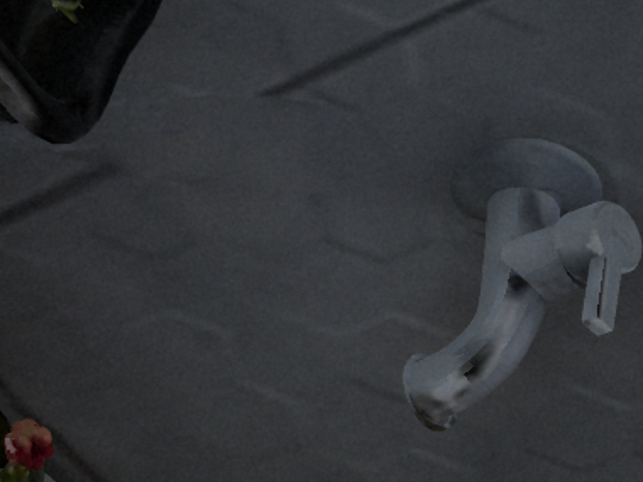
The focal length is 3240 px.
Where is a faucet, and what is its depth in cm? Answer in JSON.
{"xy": [494, 197], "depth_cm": 117.5}
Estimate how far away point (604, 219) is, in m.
1.125
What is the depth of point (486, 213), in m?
1.186
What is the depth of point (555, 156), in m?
1.167
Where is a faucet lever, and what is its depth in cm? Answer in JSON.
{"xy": [593, 239], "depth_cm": 111.8}
